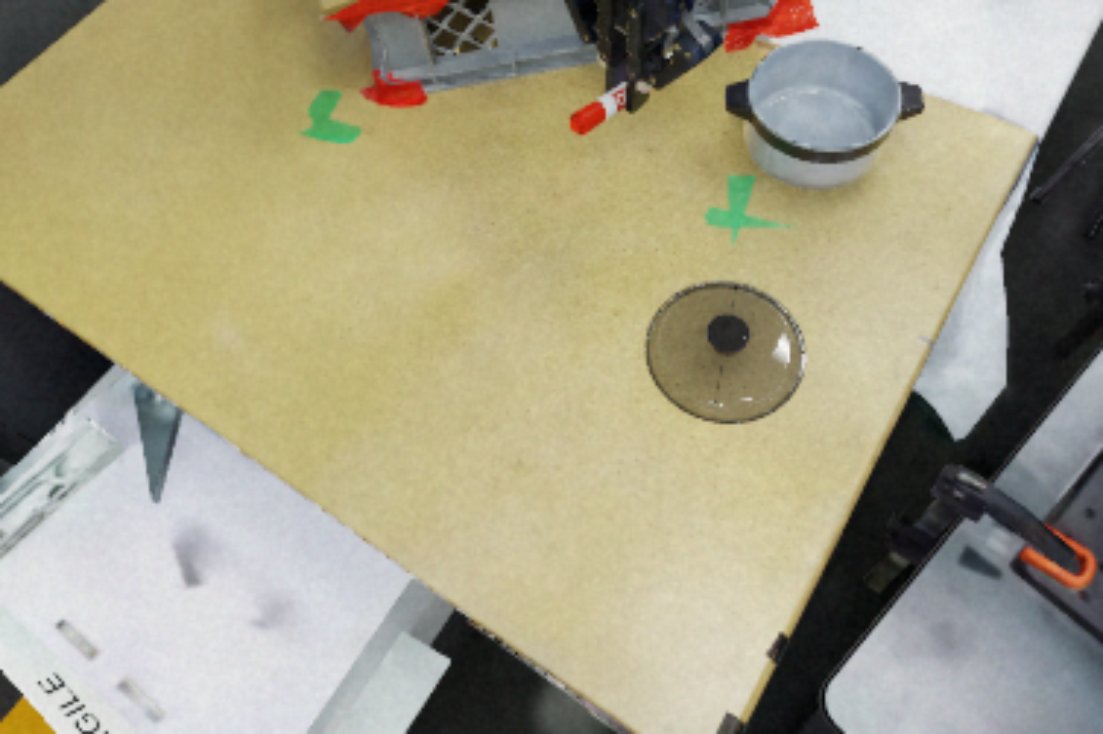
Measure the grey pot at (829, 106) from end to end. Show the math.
True span ≈ 13.6 cm
Edges: (759, 166), (873, 52)
Span in pixels = sqrt((873 - 759)^2 + (166 - 52)^2) = 161 px
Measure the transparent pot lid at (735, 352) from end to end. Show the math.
True span ≈ 12.4 cm
Edges: (644, 352), (807, 352)
Span in pixels = 807 - 644 = 163 px
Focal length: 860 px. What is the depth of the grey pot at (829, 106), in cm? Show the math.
Distance from the camera = focal length * true span / span in pixels = 860 * 13.6 / 161 = 72.6 cm
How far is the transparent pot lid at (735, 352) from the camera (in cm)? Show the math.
Distance from the camera = focal length * true span / span in pixels = 860 * 12.4 / 163 = 65.4 cm
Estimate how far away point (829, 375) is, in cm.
65.7
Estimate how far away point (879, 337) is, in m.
0.670
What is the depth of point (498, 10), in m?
0.784
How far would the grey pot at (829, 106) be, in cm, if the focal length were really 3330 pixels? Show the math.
Distance from the camera = focal length * true span / span in pixels = 3330 * 13.6 / 161 = 281.3 cm
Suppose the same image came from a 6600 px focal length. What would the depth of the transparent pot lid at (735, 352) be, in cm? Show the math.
Distance from the camera = focal length * true span / span in pixels = 6600 * 12.4 / 163 = 502.1 cm
